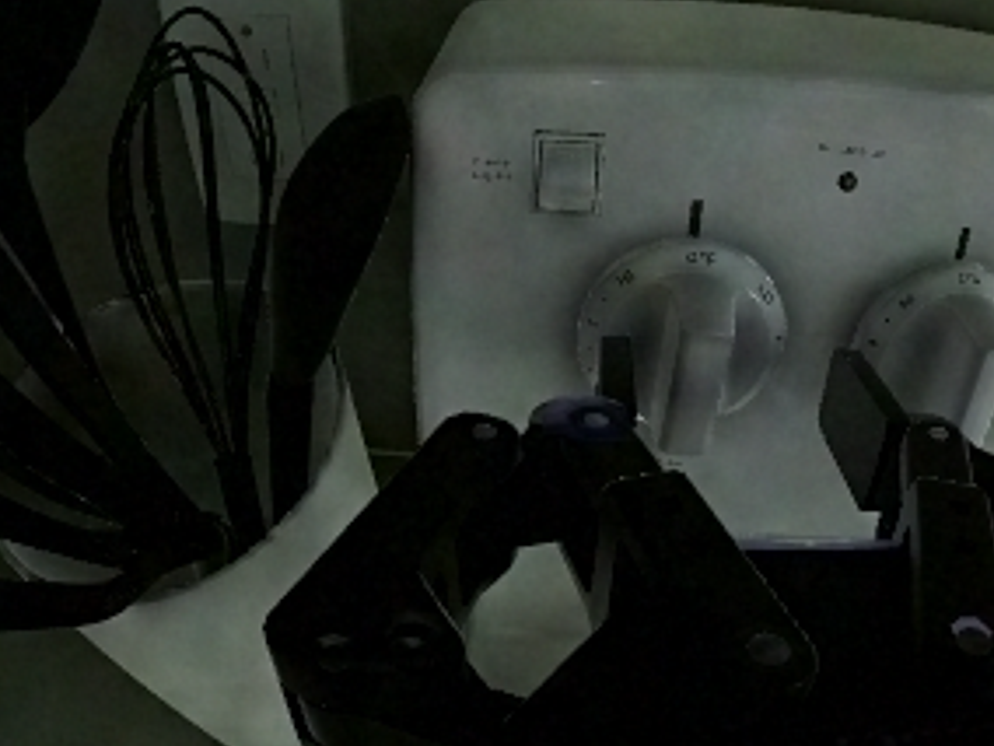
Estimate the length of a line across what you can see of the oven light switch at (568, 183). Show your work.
Real span ≈ 1.5 cm
Edges: (568, 143), (568, 210)
Span in the image = 210 - 143 = 67 px
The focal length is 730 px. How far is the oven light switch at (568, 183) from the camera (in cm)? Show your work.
Depth = focal length · real span / span in the image = 730 · 1.5 / 67 = 16.3 cm
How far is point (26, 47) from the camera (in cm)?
17.6
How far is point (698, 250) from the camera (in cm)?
16.9
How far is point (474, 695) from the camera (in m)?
0.08
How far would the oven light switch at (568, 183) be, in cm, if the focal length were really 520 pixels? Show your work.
Depth = focal length · real span / span in the image = 520 · 1.5 / 67 = 11.6 cm
